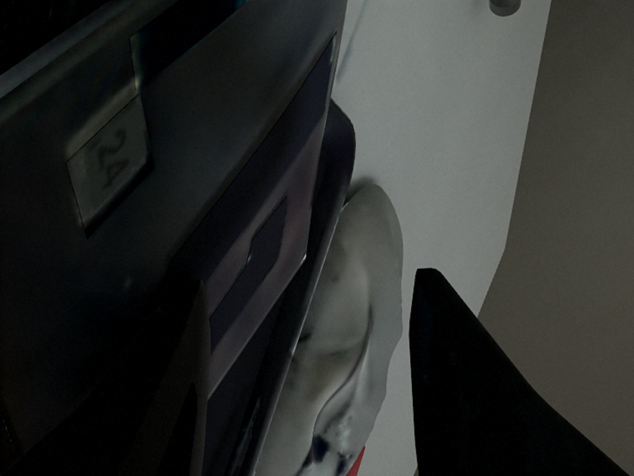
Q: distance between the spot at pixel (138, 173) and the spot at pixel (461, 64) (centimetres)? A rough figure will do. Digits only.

23

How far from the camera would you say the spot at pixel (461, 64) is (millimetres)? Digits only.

295

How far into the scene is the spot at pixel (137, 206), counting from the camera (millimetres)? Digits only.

86

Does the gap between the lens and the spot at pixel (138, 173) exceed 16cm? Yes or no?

no

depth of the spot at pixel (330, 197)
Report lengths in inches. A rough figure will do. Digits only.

7

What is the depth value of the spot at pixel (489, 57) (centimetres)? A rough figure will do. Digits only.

34

